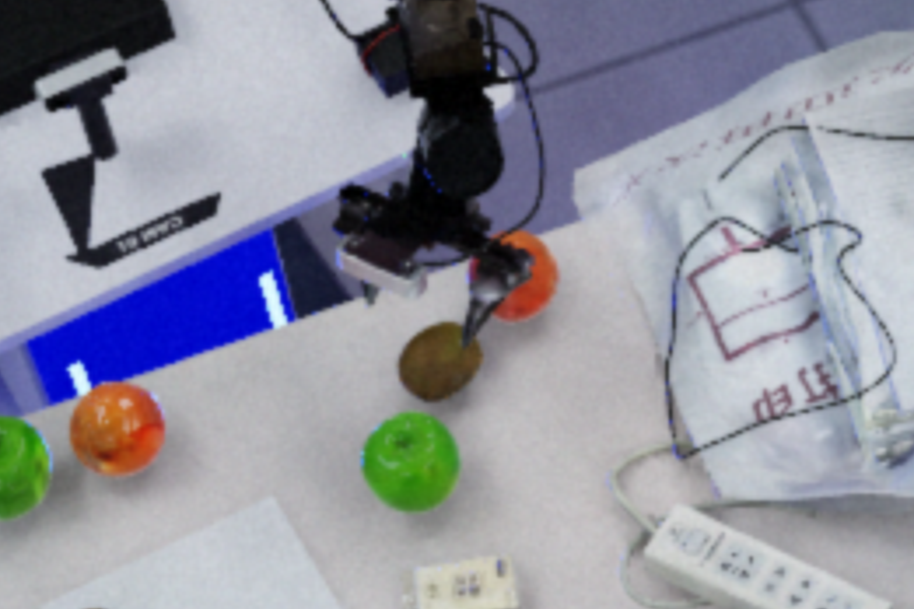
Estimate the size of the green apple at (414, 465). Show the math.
Physical size ~ 8.1 cm
Endpoints: (376, 427), (447, 498)
Size in pixels = sqrt((447 - 376)**2 + (498 - 427)**2) = 100 px
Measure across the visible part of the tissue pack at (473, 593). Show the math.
Physical size ~ 9.2 cm
Endpoints: (403, 603), (517, 587)
Size in pixels = sqrt((517 - 403)**2 + (603 - 587)**2) = 115 px
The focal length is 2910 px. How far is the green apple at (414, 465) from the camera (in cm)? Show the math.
Distance = focal length * physical size / size in pixels = 2910 * 8.1 / 100 = 235.7 cm
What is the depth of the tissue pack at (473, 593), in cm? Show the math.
Distance = focal length * physical size / size in pixels = 2910 * 9.2 / 115 = 232.8 cm
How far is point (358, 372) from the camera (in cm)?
245.1
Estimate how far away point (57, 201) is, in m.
2.564
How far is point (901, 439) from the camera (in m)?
2.313
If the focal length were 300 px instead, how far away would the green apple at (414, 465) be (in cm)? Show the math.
Distance = focal length * physical size / size in pixels = 300 * 8.1 / 100 = 24.3 cm
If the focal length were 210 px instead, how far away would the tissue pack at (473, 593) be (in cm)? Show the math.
Distance = focal length * physical size / size in pixels = 210 * 9.2 / 115 = 16.8 cm
